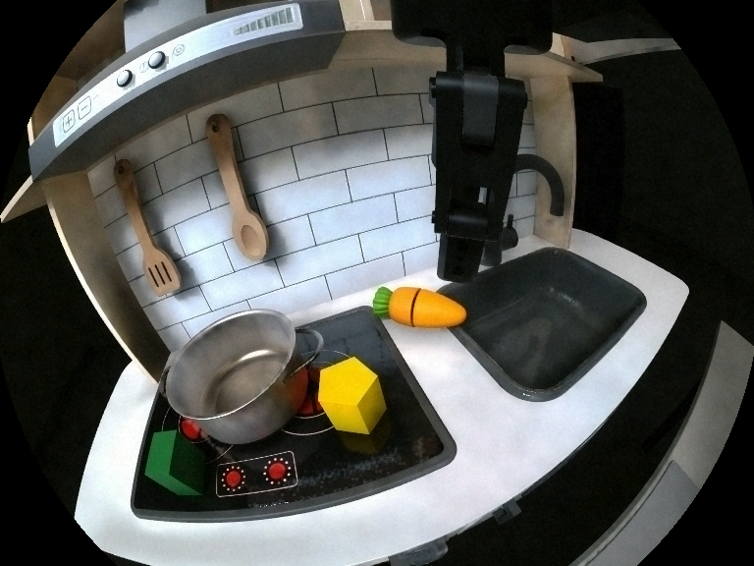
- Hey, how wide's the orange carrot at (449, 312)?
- 0.030 m
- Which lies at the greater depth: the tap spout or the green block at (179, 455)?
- the tap spout
